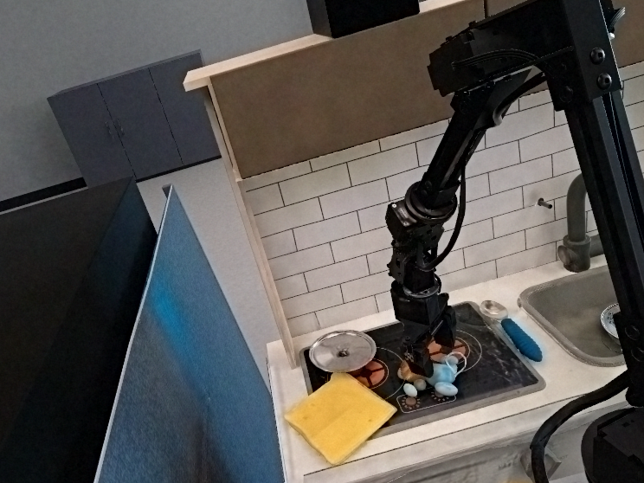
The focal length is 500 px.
**What's the distance from my viewpoint to the spot at pixel (251, 453) (metres)? No need to be exact.**
1.09 m.

**Please report the distance between the lens and the yellow folded cloth @ (348, 424). Give it in metres. No need to be exact.**
0.61 m.

**The cupboard door @ (377, 95) — depth (metres)? No need to be exact.**
0.55 m.

**What is the true 3D distance from the yellow folded cloth @ (348, 424) to the cupboard door @ (377, 95) (metres)? No need to be exact.**
0.39 m.

**Which sits further from the lens, the plush toy @ (441, 385) or the tap spout @ (573, 222)?**
The tap spout.

**the depth at the silver pot lid @ (335, 351) (metres)? No need to be exact.**
0.73 m.

**What distance separates the spoon @ (494, 312) from the camera (metres)? No need to be exact.**
0.75 m.

**Which of the spot at pixel (363, 293) and the spot at pixel (380, 107) is the camera farther from?**
The spot at pixel (363, 293).

